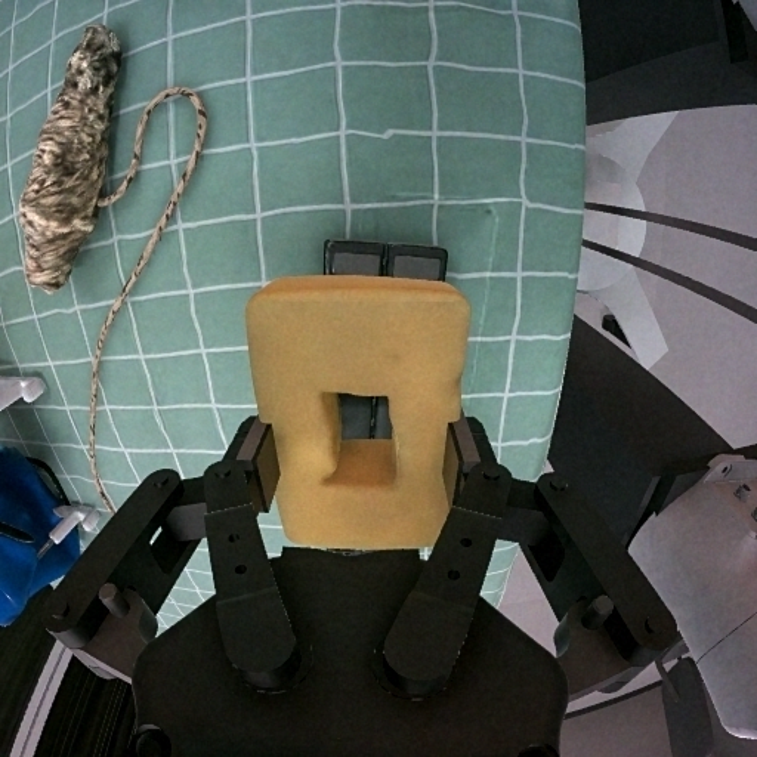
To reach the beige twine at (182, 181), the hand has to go left.
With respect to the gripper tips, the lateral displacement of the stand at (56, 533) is 29cm left.
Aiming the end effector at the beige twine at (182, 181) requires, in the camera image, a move up.
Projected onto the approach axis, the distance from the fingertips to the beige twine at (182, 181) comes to 8cm.
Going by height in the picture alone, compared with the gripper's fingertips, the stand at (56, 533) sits lower.
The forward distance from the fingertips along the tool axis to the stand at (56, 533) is 5cm.
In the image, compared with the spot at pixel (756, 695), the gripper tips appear higher.
